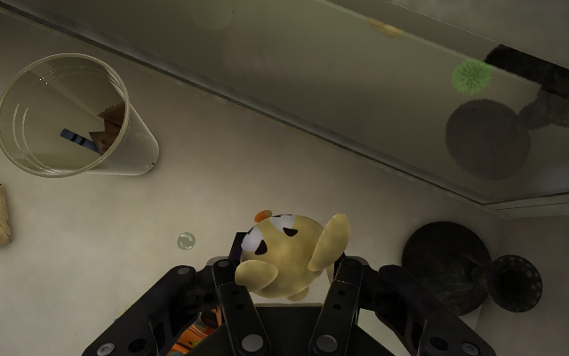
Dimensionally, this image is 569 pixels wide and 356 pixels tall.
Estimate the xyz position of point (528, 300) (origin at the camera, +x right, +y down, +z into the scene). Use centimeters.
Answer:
(17.8, 8.9, 21.2)

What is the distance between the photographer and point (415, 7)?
115 millimetres

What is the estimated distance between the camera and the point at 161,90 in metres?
0.333

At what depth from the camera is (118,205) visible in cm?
30.9

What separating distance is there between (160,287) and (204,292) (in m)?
0.022

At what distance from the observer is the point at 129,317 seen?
11.2 centimetres

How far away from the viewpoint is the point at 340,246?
5.32 inches

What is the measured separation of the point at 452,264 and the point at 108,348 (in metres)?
0.280

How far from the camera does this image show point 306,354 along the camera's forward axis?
0.099 m

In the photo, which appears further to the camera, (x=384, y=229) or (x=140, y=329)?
(x=384, y=229)

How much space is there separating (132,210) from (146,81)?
5.82 inches

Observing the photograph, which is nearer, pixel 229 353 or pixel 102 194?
pixel 229 353

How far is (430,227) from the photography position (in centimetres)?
30.5

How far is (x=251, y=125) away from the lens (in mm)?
328

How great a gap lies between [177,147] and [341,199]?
7.46 inches

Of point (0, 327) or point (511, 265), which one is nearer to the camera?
point (511, 265)

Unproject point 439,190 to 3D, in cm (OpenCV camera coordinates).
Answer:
(16.8, 1.4, 31.4)
